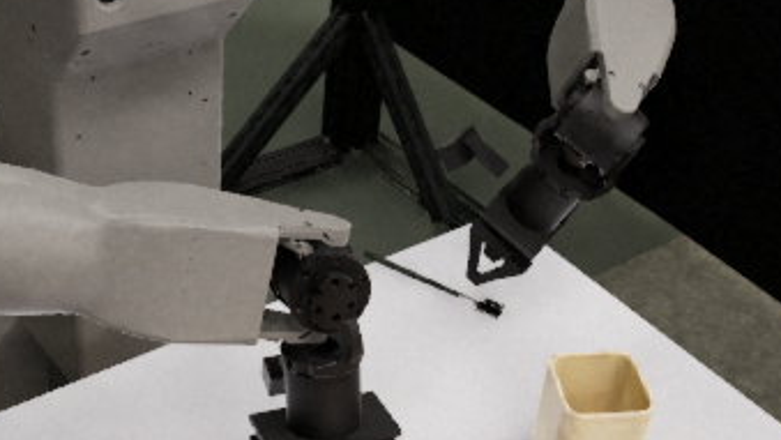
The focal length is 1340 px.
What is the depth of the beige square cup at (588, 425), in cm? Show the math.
Real size: about 9.8 cm
Opposite edges: (537, 415), (646, 437)
Apparent size = sqrt((646 - 537)^2 + (437 - 415)^2) = 111 px
Distance from the camera = focal length * real size / apparent size = 1340 * 9.8 / 111 = 118.3 cm
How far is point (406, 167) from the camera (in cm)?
275.0
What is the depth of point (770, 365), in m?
2.41
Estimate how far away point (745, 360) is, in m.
2.41
